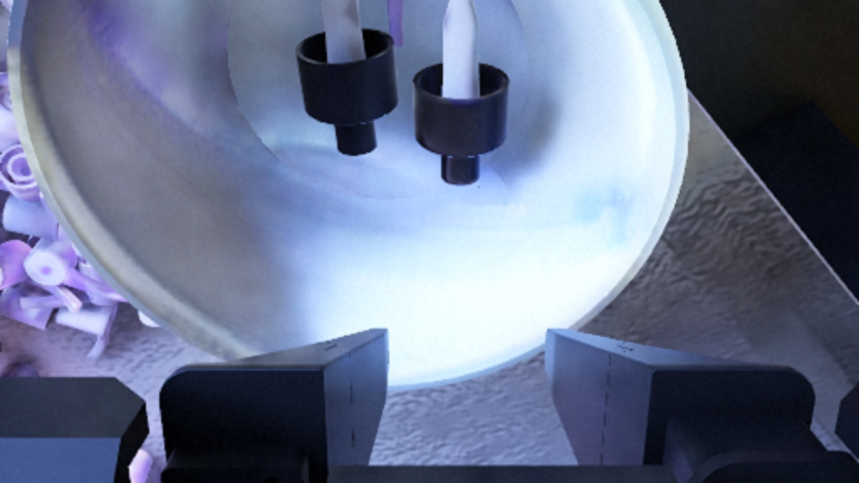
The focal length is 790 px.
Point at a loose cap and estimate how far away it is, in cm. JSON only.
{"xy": [106, 314], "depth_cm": 31.1}
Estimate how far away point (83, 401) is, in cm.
12.4
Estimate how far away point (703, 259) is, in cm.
31.1
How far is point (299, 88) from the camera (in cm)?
27.0
